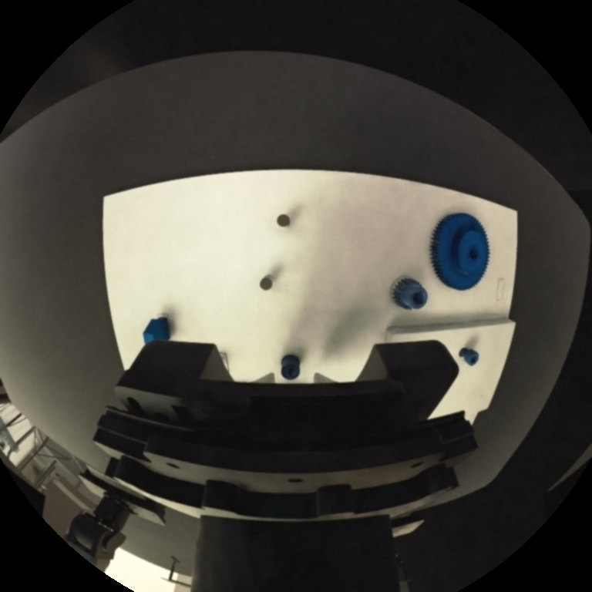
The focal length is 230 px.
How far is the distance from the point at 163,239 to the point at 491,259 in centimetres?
27.5

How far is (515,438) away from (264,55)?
2.160 ft

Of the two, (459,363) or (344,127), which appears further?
(459,363)

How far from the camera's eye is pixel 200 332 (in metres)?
0.163

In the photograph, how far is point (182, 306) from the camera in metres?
0.159

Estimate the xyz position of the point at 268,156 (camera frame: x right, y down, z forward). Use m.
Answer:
(-0.019, -0.099, 0.144)

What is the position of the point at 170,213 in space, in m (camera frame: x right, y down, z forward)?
(-0.090, -0.060, 0.144)

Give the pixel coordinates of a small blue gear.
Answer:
(410, 290)

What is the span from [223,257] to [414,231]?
13.8 centimetres

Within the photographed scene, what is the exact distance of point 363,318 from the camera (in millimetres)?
164

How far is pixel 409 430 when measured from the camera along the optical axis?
3.1 cm

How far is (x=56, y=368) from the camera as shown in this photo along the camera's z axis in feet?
0.586

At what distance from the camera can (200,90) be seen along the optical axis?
12.7 cm

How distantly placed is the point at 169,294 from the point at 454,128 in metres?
0.283

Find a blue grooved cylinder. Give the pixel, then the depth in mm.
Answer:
[288, 363], 155 mm

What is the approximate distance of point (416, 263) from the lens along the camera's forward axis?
0.156m

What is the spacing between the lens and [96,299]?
0.531 feet

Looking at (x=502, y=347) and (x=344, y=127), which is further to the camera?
(x=502, y=347)
